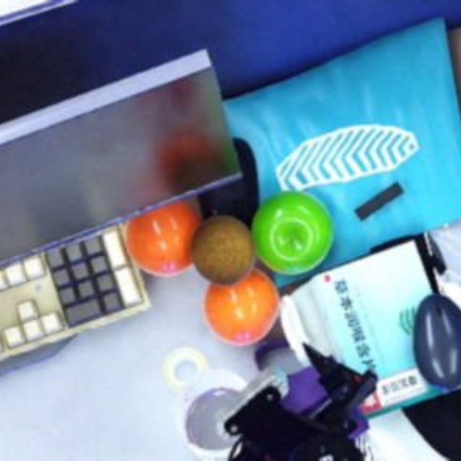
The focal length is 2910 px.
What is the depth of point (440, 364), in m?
2.744
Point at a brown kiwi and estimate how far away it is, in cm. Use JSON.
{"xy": [223, 248], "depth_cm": 278.0}
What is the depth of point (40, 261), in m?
2.849
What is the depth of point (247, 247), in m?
2.789
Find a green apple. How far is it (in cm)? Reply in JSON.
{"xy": [303, 234], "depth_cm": 279.8}
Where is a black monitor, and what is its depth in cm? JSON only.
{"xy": [175, 119], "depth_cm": 249.5}
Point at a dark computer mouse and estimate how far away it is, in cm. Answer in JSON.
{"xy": [447, 346], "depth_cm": 274.5}
